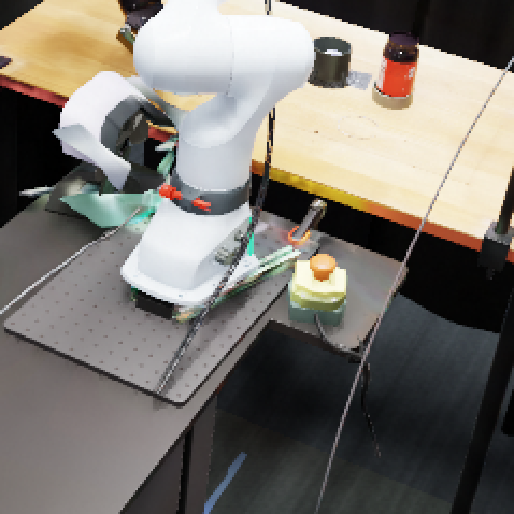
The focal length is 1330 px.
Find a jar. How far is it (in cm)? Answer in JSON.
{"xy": [396, 63], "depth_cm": 248.8}
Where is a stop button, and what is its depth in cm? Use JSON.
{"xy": [323, 293], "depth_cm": 200.0}
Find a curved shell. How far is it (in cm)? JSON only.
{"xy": [112, 97], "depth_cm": 208.0}
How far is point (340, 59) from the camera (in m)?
2.557
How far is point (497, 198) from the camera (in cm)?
233.6
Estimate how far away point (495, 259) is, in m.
2.236
